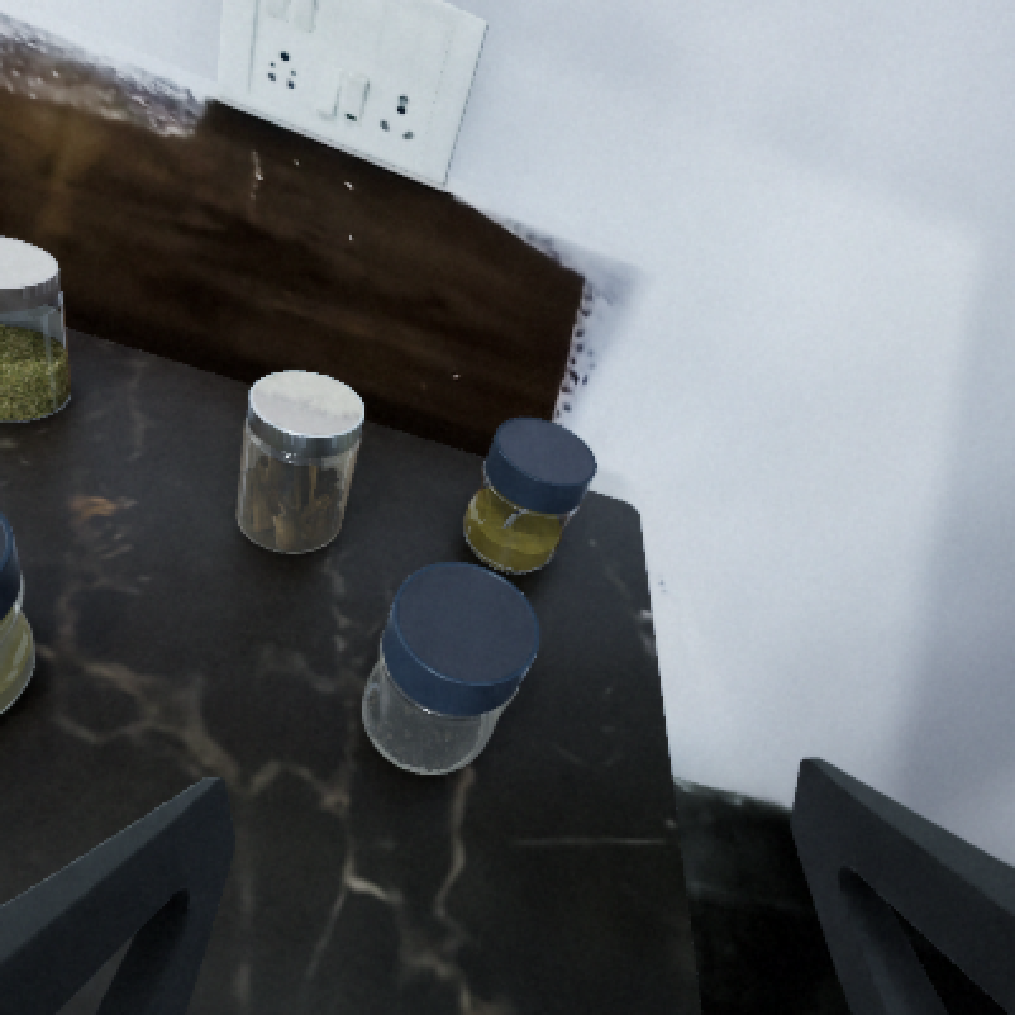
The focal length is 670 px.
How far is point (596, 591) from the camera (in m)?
0.586
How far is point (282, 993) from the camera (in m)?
0.313
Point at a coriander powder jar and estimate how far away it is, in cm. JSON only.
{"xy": [515, 542], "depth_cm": 53.8}
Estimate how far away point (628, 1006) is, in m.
0.356
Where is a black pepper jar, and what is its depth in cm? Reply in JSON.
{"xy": [431, 747], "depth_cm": 38.4}
